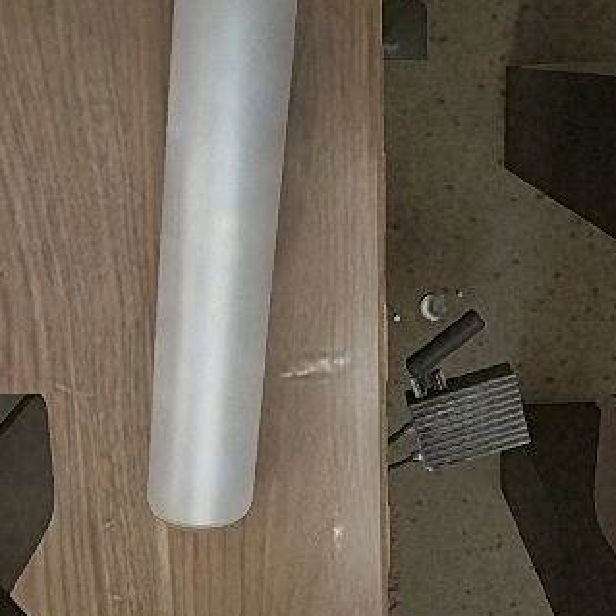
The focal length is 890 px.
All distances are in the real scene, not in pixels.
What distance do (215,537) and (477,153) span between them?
91.8cm

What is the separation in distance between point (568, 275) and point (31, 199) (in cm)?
103.3

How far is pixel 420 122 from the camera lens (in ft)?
4.031

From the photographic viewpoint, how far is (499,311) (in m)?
1.305

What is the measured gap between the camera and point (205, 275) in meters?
0.345

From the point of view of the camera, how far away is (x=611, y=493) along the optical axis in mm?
131

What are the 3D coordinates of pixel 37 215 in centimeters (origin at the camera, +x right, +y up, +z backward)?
(-11.7, 4.0, -38.7)

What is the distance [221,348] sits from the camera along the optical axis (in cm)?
35.4

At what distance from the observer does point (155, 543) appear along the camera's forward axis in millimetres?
432

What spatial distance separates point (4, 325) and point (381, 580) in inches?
8.56

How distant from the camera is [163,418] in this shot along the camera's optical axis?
1.211ft

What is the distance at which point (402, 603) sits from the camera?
4.742 ft

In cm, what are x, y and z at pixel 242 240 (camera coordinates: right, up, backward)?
(-2.5, 2.6, -34.3)

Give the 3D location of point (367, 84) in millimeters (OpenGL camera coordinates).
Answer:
(25, 94, -370)

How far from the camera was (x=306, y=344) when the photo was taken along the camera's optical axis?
40.3 centimetres
